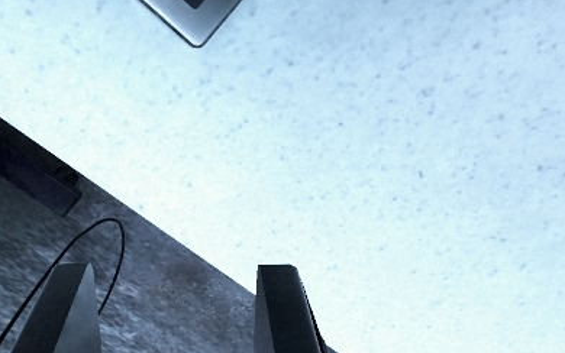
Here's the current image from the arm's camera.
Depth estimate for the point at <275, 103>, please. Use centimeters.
21.4 cm

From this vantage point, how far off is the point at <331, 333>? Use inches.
10.6 in

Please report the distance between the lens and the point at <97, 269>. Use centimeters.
122.6 cm

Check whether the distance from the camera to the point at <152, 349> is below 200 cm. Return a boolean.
true

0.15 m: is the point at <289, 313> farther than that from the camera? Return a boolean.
false

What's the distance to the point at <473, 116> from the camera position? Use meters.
0.233 m

